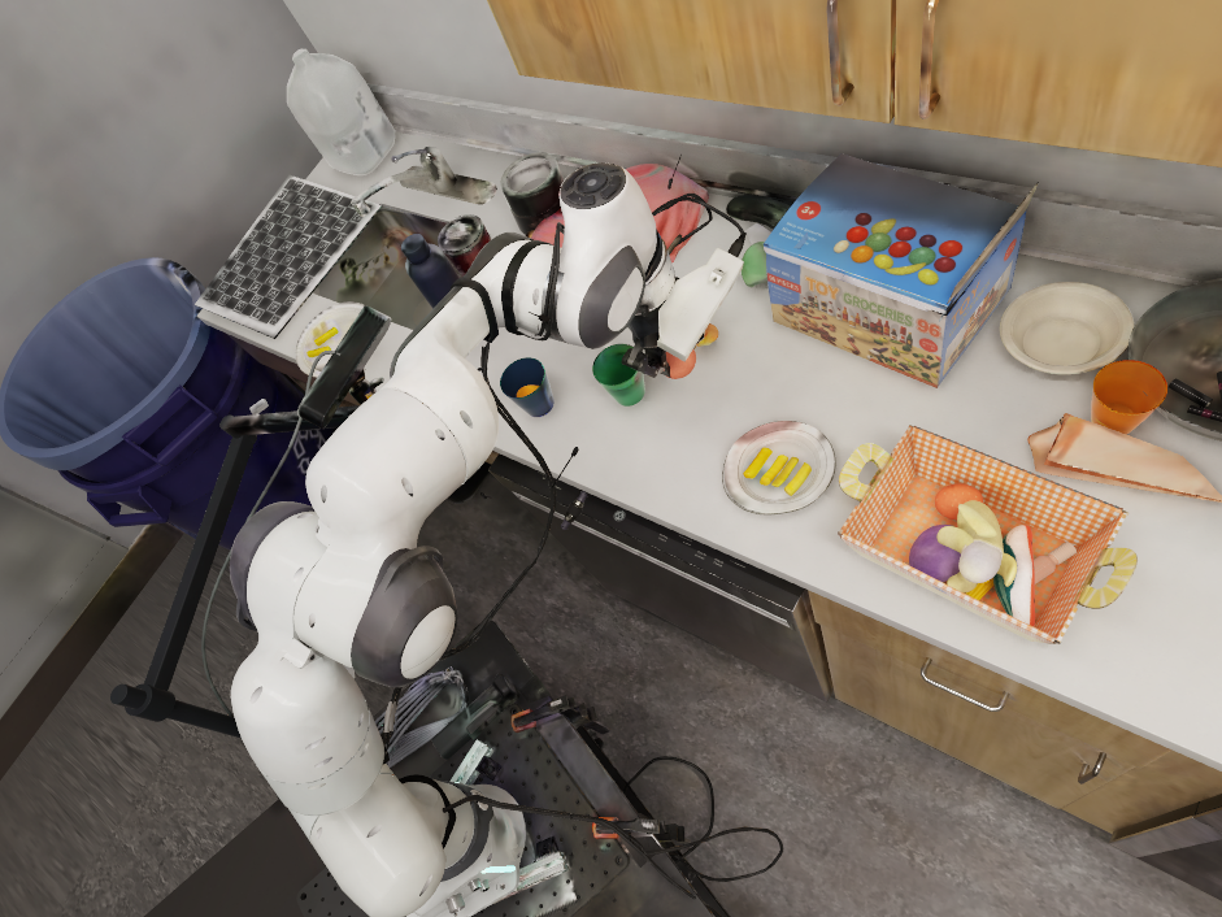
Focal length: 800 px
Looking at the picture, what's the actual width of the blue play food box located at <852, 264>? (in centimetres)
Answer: 35 cm.
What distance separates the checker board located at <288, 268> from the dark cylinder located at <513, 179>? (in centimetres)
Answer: 57 cm.
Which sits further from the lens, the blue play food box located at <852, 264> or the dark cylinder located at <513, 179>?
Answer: The dark cylinder.
